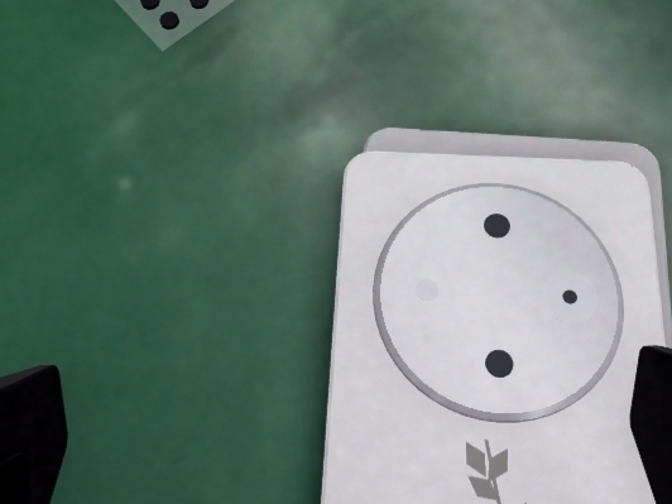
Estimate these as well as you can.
> Estimate the camera's range to the point at (588, 431). Measure in centimeters.
It's roughly 15.9 centimetres from the lens.
> Between the point at (356, 446) and the point at (52, 373), what's closest to the camera?
The point at (52, 373), it seems.
> what is distance of the point at (653, 450) to the camera
Measure in centimeters.
Depth: 11.2 centimetres.
> How far is the point at (470, 353) from me, looking through this camera, in centimeters?
It's roughly 16.4 centimetres from the lens.
> camera to the point at (622, 183) distance pls
Measure in centimeters.
Estimated at 17.8 centimetres.
